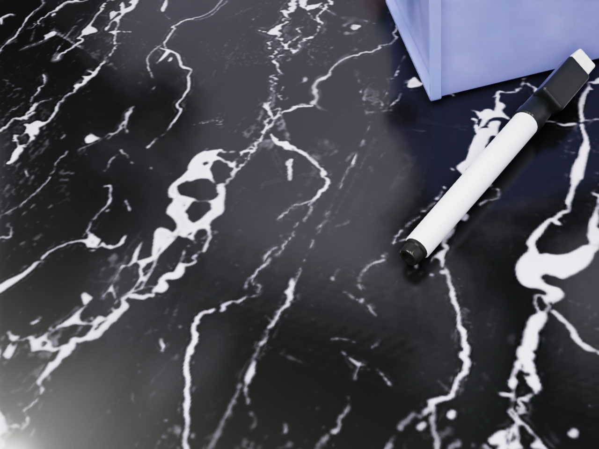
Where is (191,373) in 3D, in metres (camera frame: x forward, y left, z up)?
(0.219, 0.034, -0.046)

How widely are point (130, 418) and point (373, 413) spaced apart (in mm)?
73

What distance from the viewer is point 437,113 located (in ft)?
0.90

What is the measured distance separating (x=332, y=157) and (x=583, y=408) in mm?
126

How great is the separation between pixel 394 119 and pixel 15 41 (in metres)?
0.21

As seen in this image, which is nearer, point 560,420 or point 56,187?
point 560,420

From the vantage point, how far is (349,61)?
304mm

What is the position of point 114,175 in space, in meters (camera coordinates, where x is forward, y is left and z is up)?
(0.282, 0.074, 0.020)

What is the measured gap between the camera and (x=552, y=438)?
0.616 ft

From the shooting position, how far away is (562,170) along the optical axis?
0.24 metres

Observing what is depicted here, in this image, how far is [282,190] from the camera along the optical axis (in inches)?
10.30

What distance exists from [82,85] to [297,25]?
0.340 ft

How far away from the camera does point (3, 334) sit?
0.789ft

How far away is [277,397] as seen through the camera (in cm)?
20.9

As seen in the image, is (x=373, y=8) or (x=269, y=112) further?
(x=373, y=8)

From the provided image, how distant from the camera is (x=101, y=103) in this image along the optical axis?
31.4 cm

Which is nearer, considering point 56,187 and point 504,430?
point 504,430
